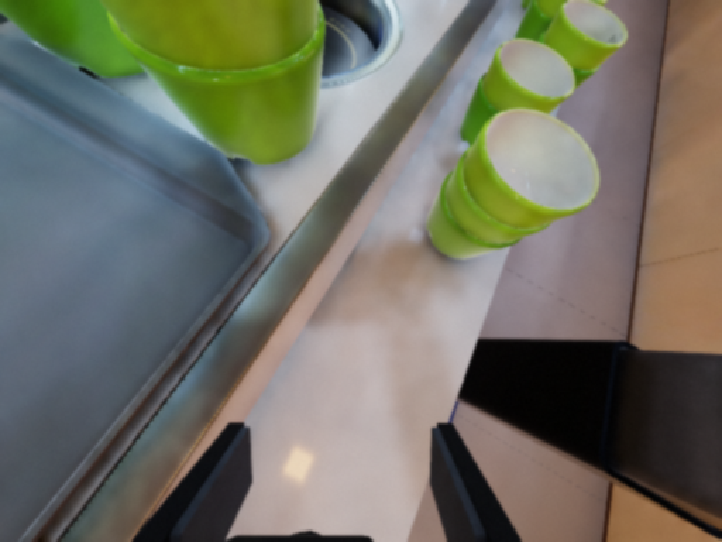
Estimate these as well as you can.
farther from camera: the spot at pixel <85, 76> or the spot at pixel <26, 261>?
the spot at pixel <85, 76>
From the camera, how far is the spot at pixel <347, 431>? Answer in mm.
228 mm
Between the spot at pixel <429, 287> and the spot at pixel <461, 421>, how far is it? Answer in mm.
1006 mm
